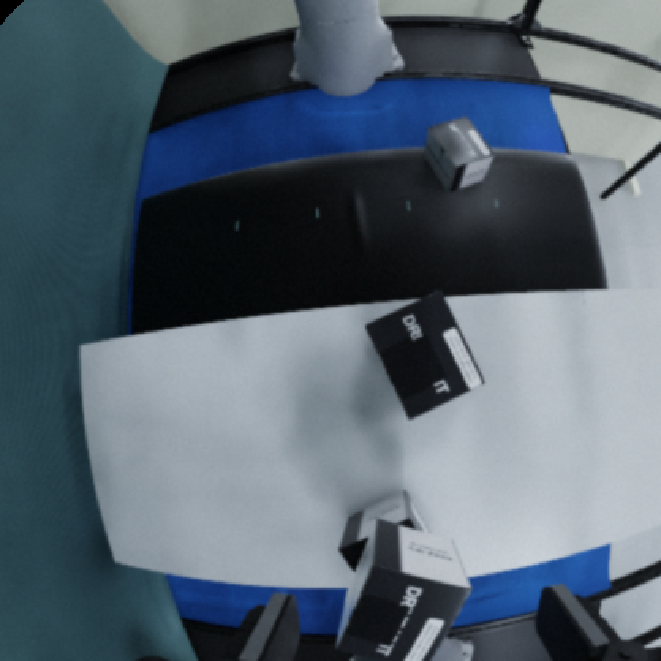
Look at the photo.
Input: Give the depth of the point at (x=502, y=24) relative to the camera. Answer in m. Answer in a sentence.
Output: The point at (x=502, y=24) has a depth from the camera of 0.444 meters.
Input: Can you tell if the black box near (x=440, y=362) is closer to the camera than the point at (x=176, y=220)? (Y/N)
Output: Y
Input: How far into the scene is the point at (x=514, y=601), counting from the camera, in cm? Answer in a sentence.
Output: From where the picture was taken, the point at (x=514, y=601) is about 34.4 centimeters away.
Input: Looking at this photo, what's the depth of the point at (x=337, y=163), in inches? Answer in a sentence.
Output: The point at (x=337, y=163) has a depth from the camera of 15.1 inches.
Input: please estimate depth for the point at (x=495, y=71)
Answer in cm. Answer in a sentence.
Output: The point at (x=495, y=71) is at a depth of 45.3 centimeters.
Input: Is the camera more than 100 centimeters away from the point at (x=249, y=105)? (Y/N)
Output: N
